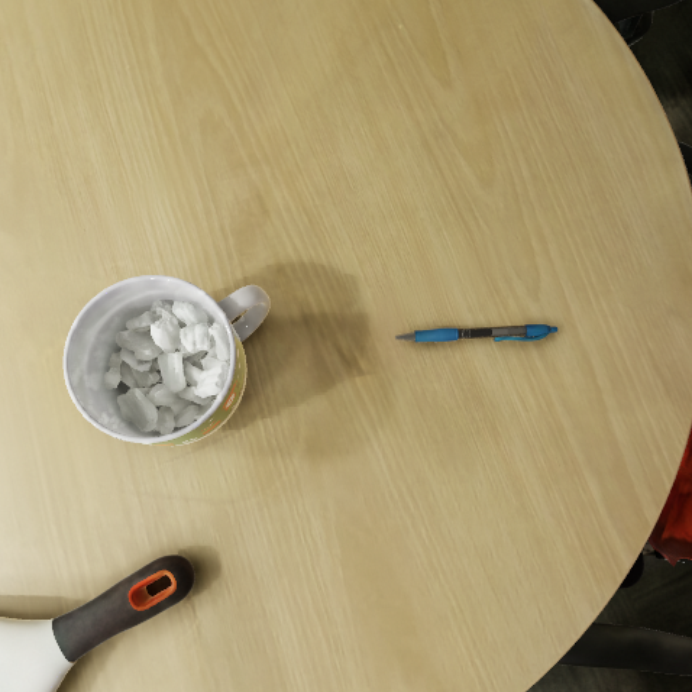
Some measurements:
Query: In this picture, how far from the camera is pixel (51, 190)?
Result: 50.0 cm.
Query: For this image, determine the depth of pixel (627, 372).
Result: 47.1 cm.
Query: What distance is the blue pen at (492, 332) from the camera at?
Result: 46.6 cm.
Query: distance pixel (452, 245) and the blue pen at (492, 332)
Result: 8.9 cm.
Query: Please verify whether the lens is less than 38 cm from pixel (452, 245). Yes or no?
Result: No.
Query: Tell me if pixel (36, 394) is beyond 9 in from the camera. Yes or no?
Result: Yes.
